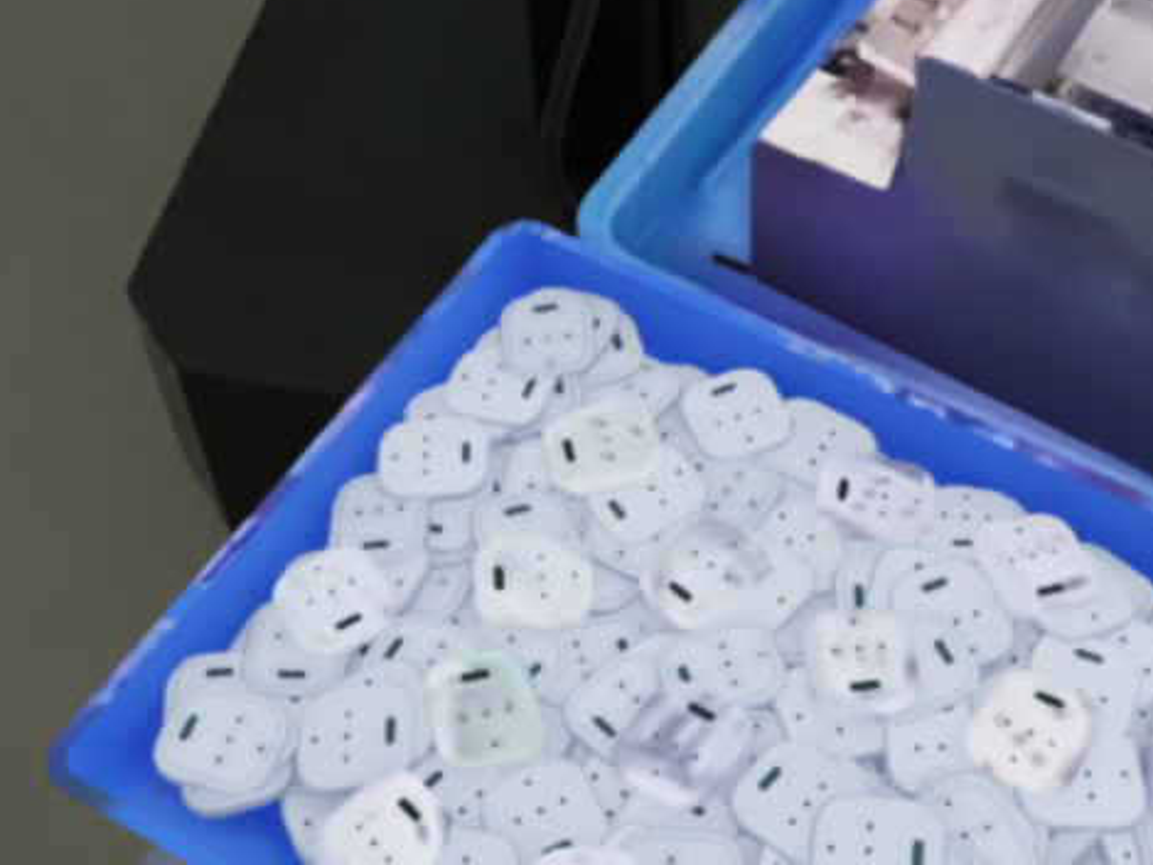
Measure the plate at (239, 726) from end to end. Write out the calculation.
True size ≈ 3.6 cm
Edges: (165, 726), (279, 757)
Size in the image = √((279 − 165)² + (757 − 726)²) = 118 px
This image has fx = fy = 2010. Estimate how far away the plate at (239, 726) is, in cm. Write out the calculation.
Depth = focal length × true size ÷ size in the image = 2010 × 3.6 ÷ 118 = 61.3 cm
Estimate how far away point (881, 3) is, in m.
0.703
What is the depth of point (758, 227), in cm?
69.6
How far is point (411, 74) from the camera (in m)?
1.547
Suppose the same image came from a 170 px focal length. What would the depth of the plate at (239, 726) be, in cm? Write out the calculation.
Depth = focal length × true size ÷ size in the image = 170 × 3.6 ÷ 118 = 5.2 cm
